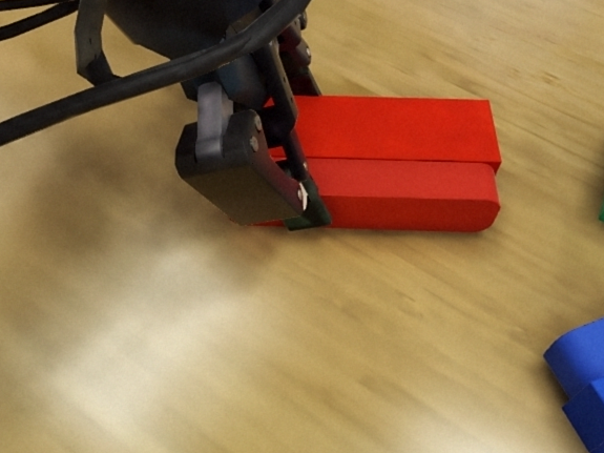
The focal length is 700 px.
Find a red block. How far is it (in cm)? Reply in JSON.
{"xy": [391, 153], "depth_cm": 32.1}
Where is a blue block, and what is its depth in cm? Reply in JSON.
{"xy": [586, 373], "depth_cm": 26.7}
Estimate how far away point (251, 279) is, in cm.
32.1
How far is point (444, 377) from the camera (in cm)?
29.4
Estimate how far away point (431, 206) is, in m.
0.315
